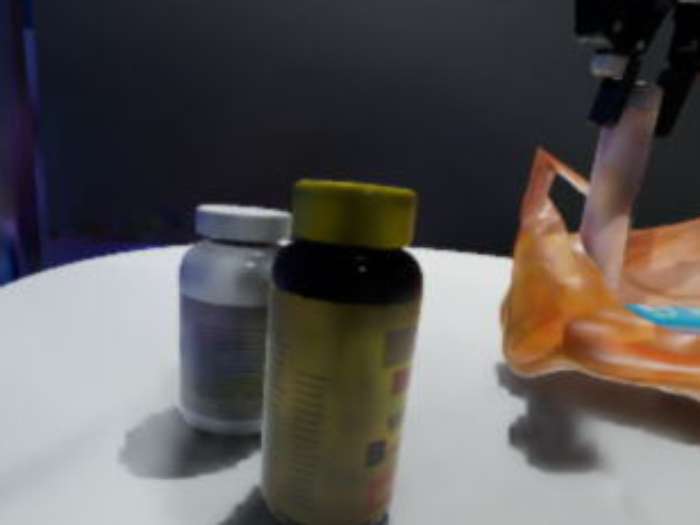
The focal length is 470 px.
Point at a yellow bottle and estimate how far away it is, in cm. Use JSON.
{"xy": [332, 326], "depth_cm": 13.4}
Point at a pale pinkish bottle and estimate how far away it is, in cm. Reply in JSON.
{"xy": [621, 148], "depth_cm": 28.6}
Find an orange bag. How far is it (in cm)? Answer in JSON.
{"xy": [557, 307], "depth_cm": 28.8}
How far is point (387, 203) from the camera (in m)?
0.132
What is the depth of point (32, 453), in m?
0.186
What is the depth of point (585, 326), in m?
0.275
